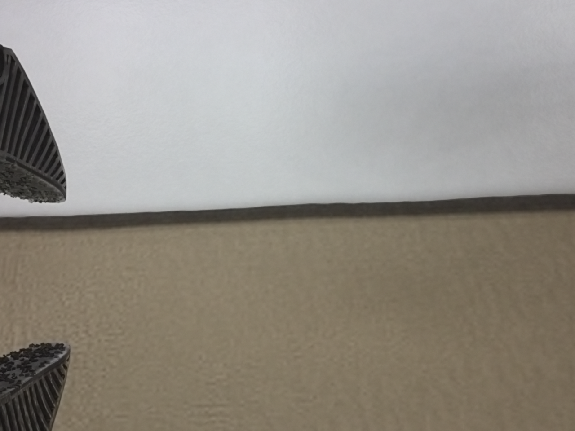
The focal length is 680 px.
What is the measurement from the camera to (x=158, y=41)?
0.376 meters

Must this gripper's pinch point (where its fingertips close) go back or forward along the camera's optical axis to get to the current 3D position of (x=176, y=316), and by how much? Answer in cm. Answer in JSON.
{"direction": "forward", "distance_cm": 10.5}

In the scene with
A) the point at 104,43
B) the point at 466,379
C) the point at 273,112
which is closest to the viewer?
the point at 466,379

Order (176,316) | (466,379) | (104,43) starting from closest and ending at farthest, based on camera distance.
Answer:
1. (466,379)
2. (176,316)
3. (104,43)

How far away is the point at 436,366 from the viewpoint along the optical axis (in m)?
0.287

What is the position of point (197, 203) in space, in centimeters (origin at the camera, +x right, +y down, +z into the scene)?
(-4.5, -0.6, 33.8)

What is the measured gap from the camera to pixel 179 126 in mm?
355

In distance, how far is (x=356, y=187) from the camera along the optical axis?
12.99 inches

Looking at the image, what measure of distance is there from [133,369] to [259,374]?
56 mm

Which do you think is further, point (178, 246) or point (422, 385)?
point (178, 246)

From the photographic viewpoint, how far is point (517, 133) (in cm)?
33.0

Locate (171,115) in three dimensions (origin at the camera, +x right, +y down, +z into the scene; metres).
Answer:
(-0.061, -0.053, 0.358)

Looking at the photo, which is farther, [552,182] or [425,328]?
[552,182]

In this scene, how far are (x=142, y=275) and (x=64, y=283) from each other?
3.7 centimetres

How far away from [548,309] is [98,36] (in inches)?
10.83

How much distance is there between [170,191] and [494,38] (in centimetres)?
18.4

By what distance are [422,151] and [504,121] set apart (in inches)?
1.68

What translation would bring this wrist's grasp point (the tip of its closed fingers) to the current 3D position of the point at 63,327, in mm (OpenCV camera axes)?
(-33, 35, 110)

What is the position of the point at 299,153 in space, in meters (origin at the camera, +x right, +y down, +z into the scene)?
(0.006, -0.031, 0.341)

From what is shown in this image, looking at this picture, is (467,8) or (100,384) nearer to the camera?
(100,384)

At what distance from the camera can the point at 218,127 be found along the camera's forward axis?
1.154 ft

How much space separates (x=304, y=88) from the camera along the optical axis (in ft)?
1.161

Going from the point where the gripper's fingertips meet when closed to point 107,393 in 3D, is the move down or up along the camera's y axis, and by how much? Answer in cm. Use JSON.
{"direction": "down", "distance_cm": 6.2}

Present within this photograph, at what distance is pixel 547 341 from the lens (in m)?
0.284

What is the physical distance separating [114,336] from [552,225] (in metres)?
0.202

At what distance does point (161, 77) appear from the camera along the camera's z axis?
0.367 metres

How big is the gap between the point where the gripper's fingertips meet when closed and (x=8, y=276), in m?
0.138
